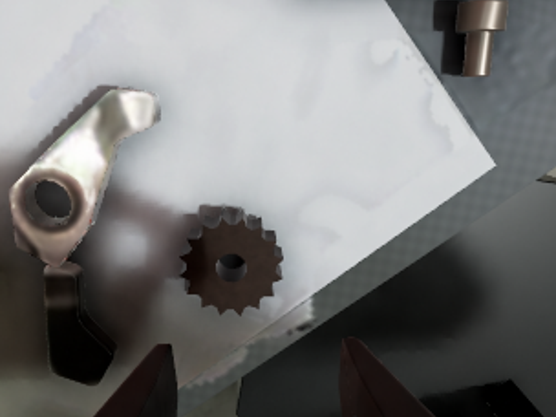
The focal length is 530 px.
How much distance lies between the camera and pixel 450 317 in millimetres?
798

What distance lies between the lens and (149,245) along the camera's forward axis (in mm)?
169

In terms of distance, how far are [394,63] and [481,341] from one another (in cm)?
74.4

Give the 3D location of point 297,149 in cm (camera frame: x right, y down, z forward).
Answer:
(0.6, -1.8, 16.5)

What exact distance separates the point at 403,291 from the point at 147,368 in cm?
72.9

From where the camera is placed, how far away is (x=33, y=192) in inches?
6.37

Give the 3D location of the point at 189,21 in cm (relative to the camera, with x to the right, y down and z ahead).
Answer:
(-2.6, -5.4, 15.4)

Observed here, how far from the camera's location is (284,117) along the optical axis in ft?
0.533

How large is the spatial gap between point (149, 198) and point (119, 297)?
0.035 m

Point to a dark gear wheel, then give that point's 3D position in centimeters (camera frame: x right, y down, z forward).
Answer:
(253, 280), at (-0.8, 2.2, 16.1)

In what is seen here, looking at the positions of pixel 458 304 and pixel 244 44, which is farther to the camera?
pixel 458 304

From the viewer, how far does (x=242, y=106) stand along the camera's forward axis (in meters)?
0.161

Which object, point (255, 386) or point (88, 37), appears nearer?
point (88, 37)

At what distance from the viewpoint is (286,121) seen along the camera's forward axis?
16.3 cm

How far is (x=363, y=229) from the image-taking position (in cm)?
17.2

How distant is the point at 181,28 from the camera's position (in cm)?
15.5

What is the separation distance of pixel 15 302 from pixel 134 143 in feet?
0.220
